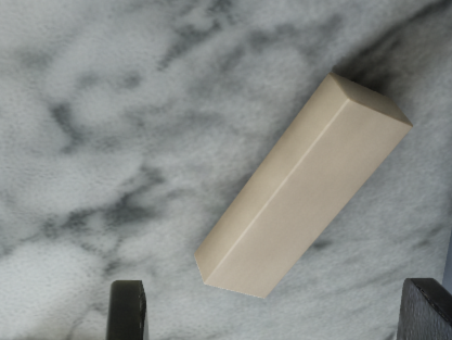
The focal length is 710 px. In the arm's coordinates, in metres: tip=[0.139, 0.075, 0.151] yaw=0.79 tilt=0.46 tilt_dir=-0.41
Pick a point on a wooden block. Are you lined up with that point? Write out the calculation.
Wooden block: at (309, 186)
Spot straight below the gripper: (204, 160)
Error right in the picture ≈ 0.028 m
Error up in the picture ≈ -0.002 m
Picture right, in the arm's axes = (cos(yaw), sin(yaw)) = (cos(0.79), sin(0.79)) = (0.704, 0.710)
Picture up, in the arm's axes = (-sin(yaw), cos(yaw)) = (-0.710, 0.704)
Move = error right × picture right + error up × picture up = 0.028 × (0.704, 0.710) + (-0.002) × (-0.710, 0.704) = (0.021, 0.018) m
Target = tip + move = (0.139, 0.075) + (0.021, 0.018) = (0.160, 0.093) m
Length of the move = √(0.021² + 0.018²) = 0.028 m
Lined up (within 0.02 m)? 0.028 ≥ 0.02, so no
